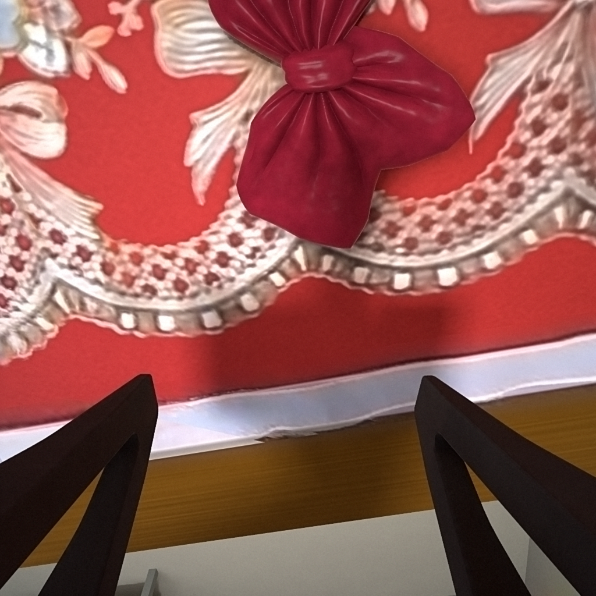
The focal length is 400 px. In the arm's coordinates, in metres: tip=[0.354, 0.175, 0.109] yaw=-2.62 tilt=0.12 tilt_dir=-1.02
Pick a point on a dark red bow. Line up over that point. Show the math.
Dark red bow: at (365, 107)
Going straight down, the gripper lands at: (287, 280)
Offset right in the picture ≈ 0.026 m
Offset up in the picture ≈ 0.072 m
Picture right, in the arm's axes = (cos(yaw), sin(yaw)) = (cos(-2.62), sin(-2.62)) = (-0.867, -0.498)
Picture up, in the arm's axes = (-sin(yaw), cos(yaw)) = (0.498, -0.867)
Move = offset right × picture right + offset up × picture up = 0.026 × (-0.867, -0.498) + 0.072 × (0.498, -0.867) = (0.013, -0.075) m
Target = tip + move = (0.354, 0.175) + (0.013, -0.075) = (0.367, 0.100) m
Distance to move = √(0.013² + (-0.075)²) = 0.076 m
Lined up to begin with (within 0.02 m)? 0.076 ≥ 0.02, so no
